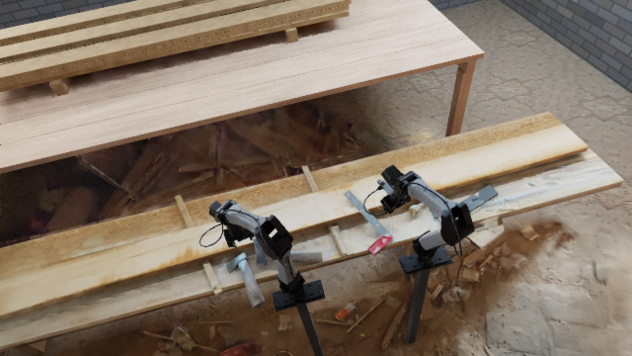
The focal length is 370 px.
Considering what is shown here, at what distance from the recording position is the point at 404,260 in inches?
62.17

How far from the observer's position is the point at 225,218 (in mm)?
1344

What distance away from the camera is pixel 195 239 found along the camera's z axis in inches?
70.38

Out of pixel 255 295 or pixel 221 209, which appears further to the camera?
pixel 255 295

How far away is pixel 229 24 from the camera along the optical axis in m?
2.811

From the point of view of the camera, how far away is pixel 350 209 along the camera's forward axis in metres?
1.797

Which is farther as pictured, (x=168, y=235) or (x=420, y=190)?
(x=168, y=235)

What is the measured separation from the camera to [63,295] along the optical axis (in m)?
1.669

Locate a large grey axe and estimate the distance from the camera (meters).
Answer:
(314, 257), 1.662 meters

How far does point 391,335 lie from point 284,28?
2.308 meters

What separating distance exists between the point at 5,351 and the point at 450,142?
235.2 cm

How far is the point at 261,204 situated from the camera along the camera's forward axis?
6.415 ft

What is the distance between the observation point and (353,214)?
1.780 m

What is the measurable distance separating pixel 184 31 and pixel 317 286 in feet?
7.362

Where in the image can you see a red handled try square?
[355,203]

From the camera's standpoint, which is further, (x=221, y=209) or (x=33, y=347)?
(x=33, y=347)

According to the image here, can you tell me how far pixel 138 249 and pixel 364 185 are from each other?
113.7 centimetres

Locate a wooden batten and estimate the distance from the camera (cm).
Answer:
(337, 237), 173.3 cm

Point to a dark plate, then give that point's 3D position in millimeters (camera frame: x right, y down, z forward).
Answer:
(492,193), at (852, 74, 1813)

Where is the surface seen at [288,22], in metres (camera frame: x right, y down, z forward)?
(-0.208, -1.194, 2.877)

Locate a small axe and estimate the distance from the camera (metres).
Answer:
[252,282], 1.625 metres

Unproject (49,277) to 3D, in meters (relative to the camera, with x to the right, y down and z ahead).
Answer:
(-1.237, 0.461, 1.742)
